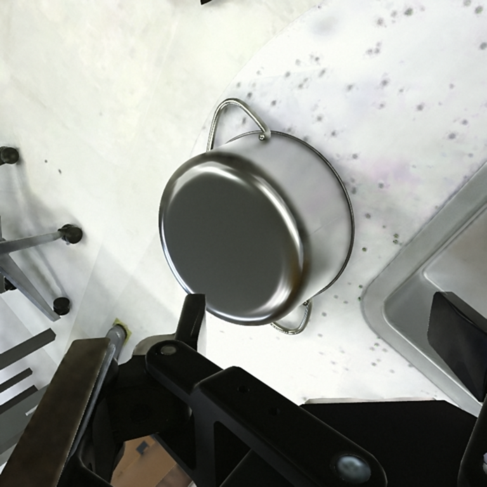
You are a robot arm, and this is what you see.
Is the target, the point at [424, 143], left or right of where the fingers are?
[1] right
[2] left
[1] right
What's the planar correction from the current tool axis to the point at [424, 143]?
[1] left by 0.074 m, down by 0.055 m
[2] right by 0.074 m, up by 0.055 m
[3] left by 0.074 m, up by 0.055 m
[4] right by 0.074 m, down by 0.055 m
[2] right by 0.074 m, up by 0.055 m
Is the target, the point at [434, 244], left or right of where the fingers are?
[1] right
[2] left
[1] right
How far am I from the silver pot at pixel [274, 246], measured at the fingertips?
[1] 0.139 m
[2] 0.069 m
[2] 0.069 m
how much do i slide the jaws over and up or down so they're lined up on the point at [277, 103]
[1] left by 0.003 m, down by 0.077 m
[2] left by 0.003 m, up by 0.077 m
[2] left by 0.003 m, up by 0.077 m
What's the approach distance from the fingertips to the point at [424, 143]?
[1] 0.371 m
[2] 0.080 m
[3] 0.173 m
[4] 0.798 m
[2] 0.080 m
